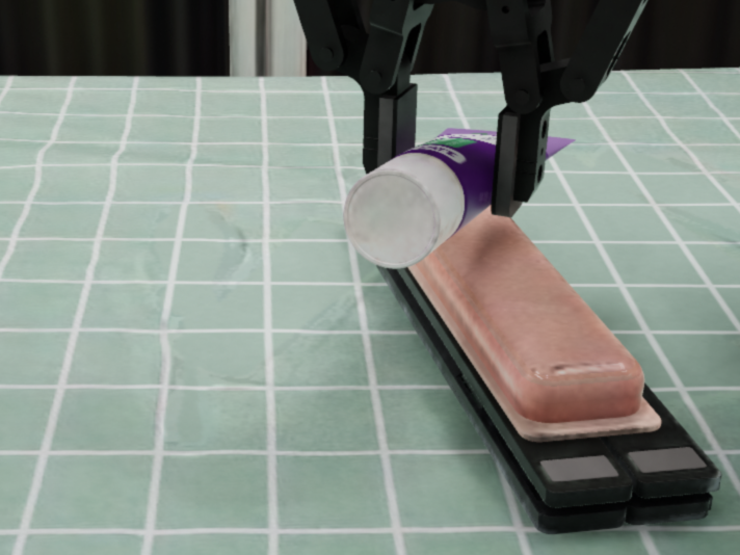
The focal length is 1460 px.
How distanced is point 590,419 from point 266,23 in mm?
786

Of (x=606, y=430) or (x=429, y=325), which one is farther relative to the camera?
(x=429, y=325)

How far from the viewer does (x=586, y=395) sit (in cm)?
49.1

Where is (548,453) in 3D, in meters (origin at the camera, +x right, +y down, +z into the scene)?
(0.058, 0.057, 0.481)

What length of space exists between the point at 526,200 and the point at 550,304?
0.167 ft

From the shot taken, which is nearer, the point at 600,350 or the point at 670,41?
the point at 600,350

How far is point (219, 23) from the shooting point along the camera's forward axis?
3.998 ft

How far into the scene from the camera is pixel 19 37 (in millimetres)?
1159

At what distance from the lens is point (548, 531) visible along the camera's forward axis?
0.465m

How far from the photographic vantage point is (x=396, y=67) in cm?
49.7

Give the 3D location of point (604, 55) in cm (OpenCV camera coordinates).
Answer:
(7.5, -7.1, 47.1)

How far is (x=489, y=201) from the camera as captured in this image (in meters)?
0.504

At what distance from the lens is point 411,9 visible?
48.7 cm

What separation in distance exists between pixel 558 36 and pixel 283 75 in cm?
24.8

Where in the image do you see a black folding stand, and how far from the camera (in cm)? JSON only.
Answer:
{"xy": [552, 485], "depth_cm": 46.3}

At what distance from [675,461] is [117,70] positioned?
2.681ft

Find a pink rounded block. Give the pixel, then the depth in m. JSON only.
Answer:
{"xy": [482, 269], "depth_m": 0.563}

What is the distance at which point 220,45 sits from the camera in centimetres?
122.6
